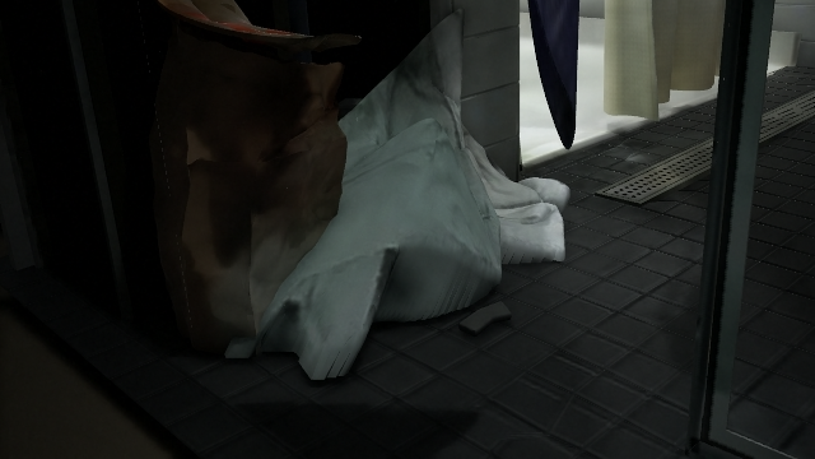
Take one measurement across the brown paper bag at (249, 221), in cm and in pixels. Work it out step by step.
Physical size ≈ 27.3 cm
Edge pixels: (245, 337), (257, 27)
Size in pixels = √((257 - 245)² + (337 - 27)²) = 310 px
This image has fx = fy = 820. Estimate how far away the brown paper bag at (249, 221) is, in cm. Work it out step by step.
Distance = focal length × physical size / size in pixels = 820 × 27.3 / 310 = 72.2 cm
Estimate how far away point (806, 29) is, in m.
1.74
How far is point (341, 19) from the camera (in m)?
1.10
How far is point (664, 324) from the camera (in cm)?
78.1
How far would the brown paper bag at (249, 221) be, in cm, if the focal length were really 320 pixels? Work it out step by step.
Distance = focal length × physical size / size in pixels = 320 × 27.3 / 310 = 28.2 cm
